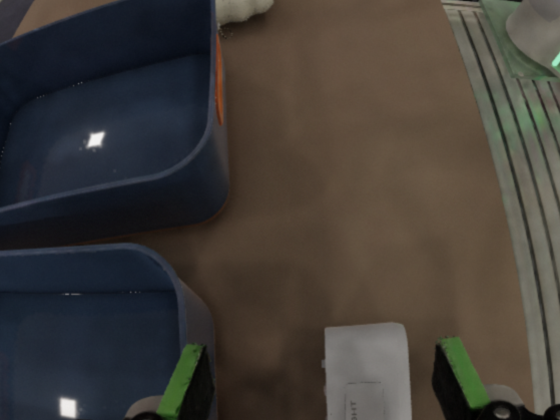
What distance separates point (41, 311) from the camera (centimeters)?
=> The z-distance from the camera to point (41, 311) is 29.4 centimeters.
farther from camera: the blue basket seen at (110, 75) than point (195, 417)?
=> Yes.
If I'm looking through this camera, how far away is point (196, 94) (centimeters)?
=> The distance between the lens and point (196, 94) is 36.1 centimeters.
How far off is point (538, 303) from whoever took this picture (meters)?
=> In camera coordinates, point (538, 303) has a depth of 0.396 meters.
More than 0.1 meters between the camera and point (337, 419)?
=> Yes.
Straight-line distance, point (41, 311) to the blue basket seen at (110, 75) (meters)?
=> The distance of point (41, 311) from the blue basket seen at (110, 75) is about 0.246 meters.
